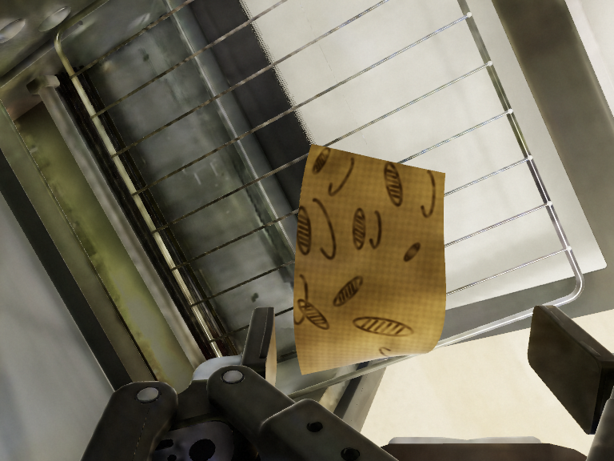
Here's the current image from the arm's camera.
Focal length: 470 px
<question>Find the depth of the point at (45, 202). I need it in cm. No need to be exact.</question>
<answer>17</answer>
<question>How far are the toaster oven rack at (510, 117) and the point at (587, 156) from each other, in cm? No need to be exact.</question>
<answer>5</answer>
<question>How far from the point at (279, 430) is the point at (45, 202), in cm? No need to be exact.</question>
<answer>13</answer>
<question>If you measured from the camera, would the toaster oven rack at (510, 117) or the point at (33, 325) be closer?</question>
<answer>point at (33, 325)</answer>
